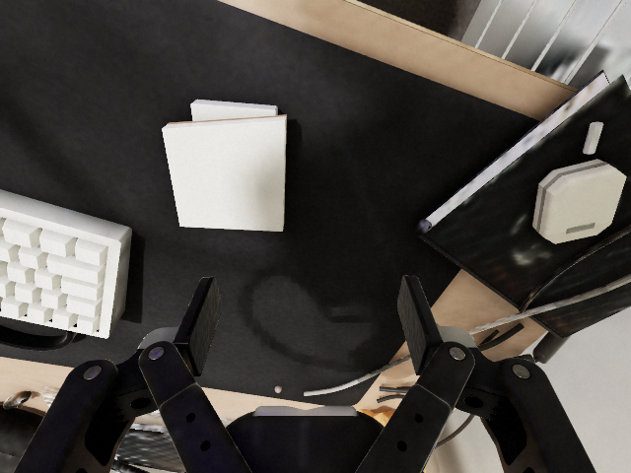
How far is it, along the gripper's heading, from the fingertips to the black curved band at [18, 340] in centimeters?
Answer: 8.8 cm
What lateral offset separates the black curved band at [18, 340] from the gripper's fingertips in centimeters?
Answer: 30.3 cm to the left
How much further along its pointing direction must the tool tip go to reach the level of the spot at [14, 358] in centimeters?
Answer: 9.9 cm
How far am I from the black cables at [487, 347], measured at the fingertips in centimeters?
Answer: 27.8 cm
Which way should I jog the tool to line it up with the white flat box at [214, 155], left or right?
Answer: left
